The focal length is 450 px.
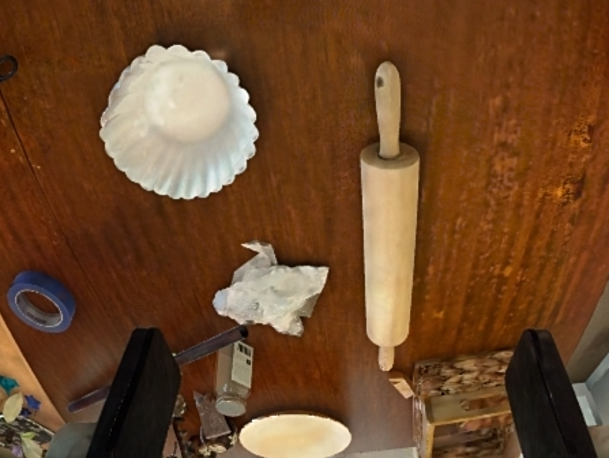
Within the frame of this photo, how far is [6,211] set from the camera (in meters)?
0.50

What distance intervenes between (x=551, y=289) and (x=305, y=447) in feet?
1.94

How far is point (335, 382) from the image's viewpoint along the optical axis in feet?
2.38

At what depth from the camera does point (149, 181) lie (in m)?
0.43

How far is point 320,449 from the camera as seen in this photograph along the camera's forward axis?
2.825 feet

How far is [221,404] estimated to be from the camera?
1.874 ft

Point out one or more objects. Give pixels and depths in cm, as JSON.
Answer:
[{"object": "white plate", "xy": [324, 440], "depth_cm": 85.0}, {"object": "wooden rolling pin", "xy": [397, 229], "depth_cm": 44.8}, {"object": "white fluted container", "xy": [206, 117], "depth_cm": 43.6}, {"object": "white crumpled paper", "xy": [262, 303], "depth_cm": 56.0}]

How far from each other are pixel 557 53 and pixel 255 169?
0.34 meters

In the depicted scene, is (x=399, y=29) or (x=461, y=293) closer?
(x=399, y=29)

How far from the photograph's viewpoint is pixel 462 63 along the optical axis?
395 millimetres

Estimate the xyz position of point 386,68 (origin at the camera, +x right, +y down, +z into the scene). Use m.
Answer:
(0.068, -0.139, 0.368)

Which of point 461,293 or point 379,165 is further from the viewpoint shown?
point 461,293

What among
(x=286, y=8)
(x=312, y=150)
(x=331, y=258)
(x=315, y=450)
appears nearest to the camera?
(x=286, y=8)

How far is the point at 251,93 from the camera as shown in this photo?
1.379ft

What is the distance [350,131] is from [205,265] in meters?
0.25

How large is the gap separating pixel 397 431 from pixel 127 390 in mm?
887

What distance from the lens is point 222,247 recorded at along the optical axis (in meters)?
0.54

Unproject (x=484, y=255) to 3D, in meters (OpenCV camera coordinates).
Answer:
(0.230, 0.032, 0.547)
